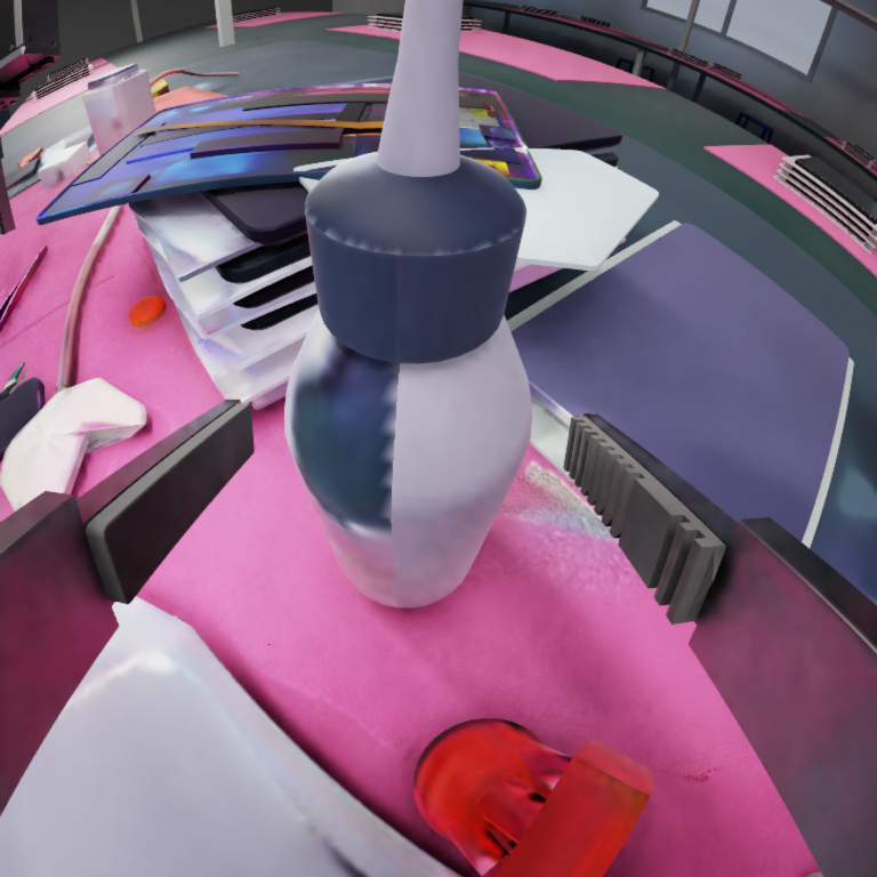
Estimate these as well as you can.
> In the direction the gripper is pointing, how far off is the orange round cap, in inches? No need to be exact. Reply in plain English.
Something like 5 inches.
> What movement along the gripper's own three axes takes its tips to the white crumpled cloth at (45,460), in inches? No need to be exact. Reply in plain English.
To get to the white crumpled cloth: 7 inches left, 1 inch down and 2 inches forward.
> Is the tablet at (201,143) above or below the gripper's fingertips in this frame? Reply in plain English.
The tablet at (201,143) appears above the gripper's fingertips in the frame.
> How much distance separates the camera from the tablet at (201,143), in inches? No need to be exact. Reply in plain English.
Roughly 7 inches from the viewpoint.
